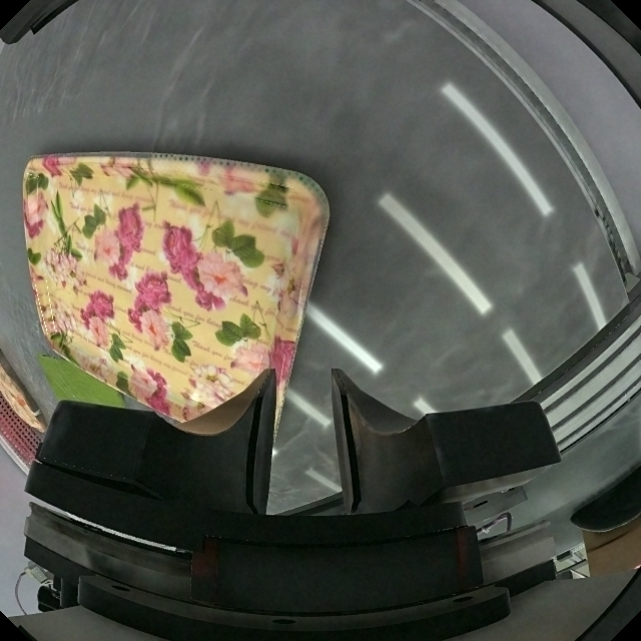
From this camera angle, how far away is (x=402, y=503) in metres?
0.04

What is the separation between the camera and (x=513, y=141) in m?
0.12

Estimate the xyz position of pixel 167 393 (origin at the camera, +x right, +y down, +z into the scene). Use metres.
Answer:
(-0.140, 0.066, 0.242)

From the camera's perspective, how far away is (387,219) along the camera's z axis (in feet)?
0.50

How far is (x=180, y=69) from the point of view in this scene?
12.5 centimetres

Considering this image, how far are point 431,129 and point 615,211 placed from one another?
17.1 cm

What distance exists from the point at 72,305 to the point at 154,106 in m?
0.21

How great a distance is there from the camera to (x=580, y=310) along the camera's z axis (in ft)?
0.49

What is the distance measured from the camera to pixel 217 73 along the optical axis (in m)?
0.13

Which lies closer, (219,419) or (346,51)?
(219,419)

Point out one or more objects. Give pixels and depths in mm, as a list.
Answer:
- floral tray (137, 316): 210 mm

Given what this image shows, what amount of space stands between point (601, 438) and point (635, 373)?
0.257 feet

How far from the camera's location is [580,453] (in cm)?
19.9

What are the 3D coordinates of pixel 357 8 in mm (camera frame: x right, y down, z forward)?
(20, -170, 97)

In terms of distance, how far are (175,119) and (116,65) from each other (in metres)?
0.09

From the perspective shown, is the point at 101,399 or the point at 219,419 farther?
the point at 101,399

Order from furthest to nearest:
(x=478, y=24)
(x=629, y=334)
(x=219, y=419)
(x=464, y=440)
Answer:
(x=629, y=334), (x=478, y=24), (x=219, y=419), (x=464, y=440)

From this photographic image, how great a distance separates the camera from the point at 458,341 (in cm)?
17.6
